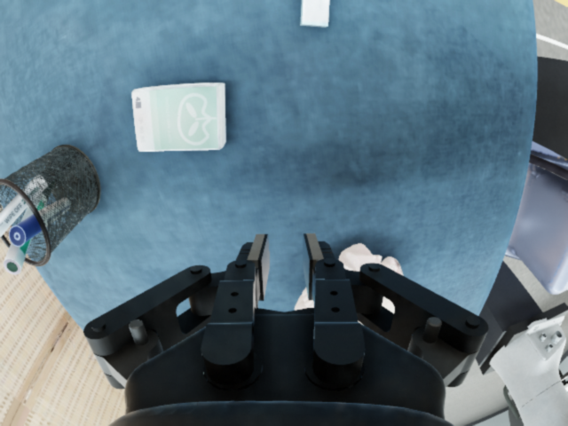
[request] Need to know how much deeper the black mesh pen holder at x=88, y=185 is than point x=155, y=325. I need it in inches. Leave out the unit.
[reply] 5.5
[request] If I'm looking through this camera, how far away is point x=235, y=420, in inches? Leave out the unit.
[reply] 0.9
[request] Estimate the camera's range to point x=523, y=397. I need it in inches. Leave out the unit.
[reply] 12.1
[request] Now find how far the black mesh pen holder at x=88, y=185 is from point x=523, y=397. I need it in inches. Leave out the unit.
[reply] 30.3
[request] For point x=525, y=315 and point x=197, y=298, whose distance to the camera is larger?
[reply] point x=525, y=315
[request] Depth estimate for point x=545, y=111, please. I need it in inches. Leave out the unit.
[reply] 10.5
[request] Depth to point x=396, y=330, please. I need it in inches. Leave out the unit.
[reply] 3.6
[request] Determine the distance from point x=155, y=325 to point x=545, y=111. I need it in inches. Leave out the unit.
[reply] 20.3
